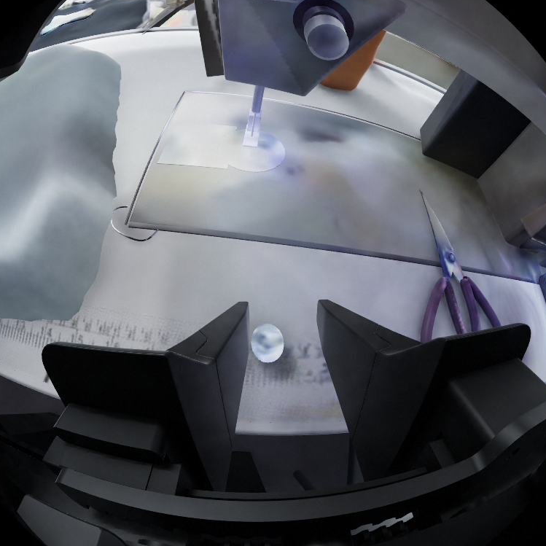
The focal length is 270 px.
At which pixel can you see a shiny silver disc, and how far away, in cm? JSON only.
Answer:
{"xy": [264, 342], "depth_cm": 14.0}

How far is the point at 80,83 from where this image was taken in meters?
0.15

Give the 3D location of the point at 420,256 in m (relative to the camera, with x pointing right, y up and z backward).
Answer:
(0.117, 0.013, -0.193)

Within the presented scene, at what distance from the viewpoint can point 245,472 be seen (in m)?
0.51

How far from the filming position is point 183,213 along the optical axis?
173 mm

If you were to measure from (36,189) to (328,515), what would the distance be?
17.5cm

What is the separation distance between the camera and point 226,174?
0.19 m

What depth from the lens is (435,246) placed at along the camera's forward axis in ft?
0.66

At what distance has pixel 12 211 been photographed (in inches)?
3.86

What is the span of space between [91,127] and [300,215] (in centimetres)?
16.8

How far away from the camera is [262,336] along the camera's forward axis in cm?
14.2

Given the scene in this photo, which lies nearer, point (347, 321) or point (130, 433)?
point (130, 433)

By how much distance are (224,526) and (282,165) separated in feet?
0.71

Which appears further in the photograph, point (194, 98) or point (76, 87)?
point (194, 98)

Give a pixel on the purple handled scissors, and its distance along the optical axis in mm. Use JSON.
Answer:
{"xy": [472, 291], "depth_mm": 182}

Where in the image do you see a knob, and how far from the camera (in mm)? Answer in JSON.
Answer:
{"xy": [322, 29], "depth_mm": 65}

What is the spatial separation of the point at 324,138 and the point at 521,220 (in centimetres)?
22.7

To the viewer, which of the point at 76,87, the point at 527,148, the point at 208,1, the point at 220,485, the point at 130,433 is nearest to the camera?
the point at 130,433

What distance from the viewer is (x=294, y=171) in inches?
8.04

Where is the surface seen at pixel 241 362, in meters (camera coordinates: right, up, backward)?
(-0.011, -0.030, -0.087)
